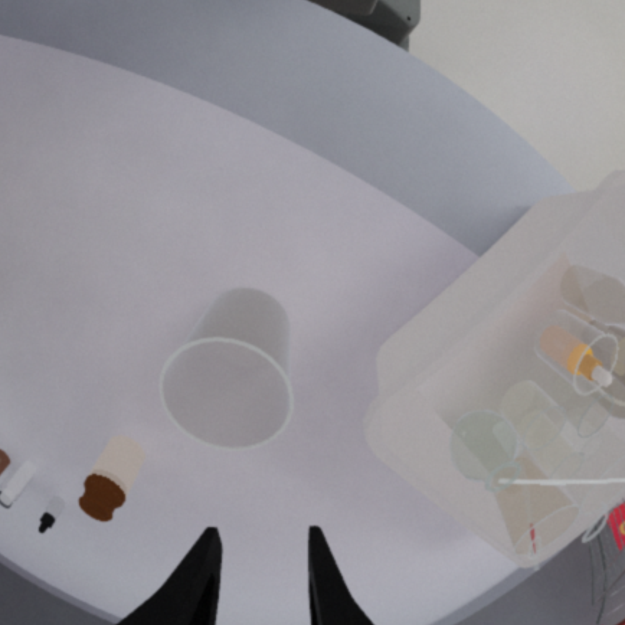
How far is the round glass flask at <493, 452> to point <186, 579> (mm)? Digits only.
252
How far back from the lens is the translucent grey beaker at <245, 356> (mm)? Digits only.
271
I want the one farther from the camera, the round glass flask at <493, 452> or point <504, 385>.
point <504, 385>
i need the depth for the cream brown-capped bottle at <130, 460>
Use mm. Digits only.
277
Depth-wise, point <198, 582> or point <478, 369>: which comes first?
point <198, 582>
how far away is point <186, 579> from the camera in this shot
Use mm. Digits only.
66
